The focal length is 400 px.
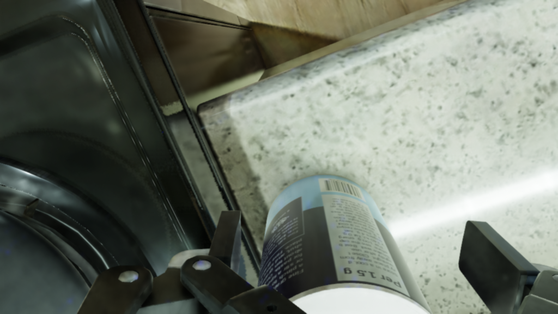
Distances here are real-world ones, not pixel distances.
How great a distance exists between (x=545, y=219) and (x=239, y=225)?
255mm

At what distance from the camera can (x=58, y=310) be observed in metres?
0.20

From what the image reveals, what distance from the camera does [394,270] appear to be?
0.17 m

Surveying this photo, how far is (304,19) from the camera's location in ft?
3.53

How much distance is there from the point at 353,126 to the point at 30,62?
19.5 centimetres

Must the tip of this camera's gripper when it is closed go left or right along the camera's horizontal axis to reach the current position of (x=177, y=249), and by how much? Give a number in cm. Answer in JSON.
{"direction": "left", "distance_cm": 9.0}

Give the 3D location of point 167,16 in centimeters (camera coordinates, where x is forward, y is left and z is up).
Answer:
(31.0, 8.6, 10.9)

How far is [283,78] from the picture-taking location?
0.892 feet

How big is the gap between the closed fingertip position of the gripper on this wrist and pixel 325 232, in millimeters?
29

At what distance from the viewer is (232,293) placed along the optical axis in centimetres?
9.8

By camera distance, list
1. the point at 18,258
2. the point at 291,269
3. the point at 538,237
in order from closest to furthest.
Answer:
the point at 291,269 → the point at 18,258 → the point at 538,237

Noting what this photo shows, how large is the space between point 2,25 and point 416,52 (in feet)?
0.76

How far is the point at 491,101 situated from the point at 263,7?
89.8cm

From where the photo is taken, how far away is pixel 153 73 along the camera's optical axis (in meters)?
0.22

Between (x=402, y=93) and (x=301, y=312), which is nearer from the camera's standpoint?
(x=301, y=312)

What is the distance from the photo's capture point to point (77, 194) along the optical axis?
0.759 ft

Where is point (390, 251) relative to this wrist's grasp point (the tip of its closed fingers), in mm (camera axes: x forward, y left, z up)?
(25, -26, -17)

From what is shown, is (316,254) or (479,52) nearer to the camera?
(316,254)

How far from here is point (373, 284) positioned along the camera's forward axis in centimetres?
15.6

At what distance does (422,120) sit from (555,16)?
10.1cm

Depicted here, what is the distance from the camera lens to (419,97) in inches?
10.49

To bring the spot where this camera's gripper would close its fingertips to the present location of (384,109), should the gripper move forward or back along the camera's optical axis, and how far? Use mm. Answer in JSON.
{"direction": "forward", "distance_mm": 99}

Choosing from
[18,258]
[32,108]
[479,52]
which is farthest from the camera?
[479,52]

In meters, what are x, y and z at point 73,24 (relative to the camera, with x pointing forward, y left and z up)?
(0.199, 0.102, 0.066)

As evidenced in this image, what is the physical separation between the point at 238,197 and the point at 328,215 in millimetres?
92

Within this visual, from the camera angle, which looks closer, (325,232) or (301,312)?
(301,312)

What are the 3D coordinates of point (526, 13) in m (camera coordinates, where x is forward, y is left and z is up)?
(0.250, -0.154, 0.089)
